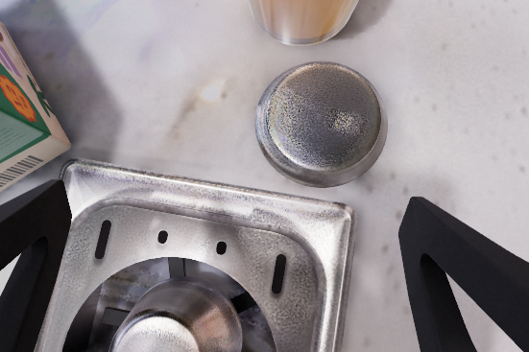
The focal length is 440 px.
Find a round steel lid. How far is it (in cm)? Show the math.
Pixel: (312, 141)
Edge pixels: (254, 124), (387, 124)
Apparent size = 387 − 254 = 133 px
True size ≈ 7.0 cm
Depth = focal length × true size / apparent size = 440 × 7.0 / 133 = 23.2 cm
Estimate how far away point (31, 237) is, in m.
0.096
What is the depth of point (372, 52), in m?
0.244
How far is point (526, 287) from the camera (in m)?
0.071
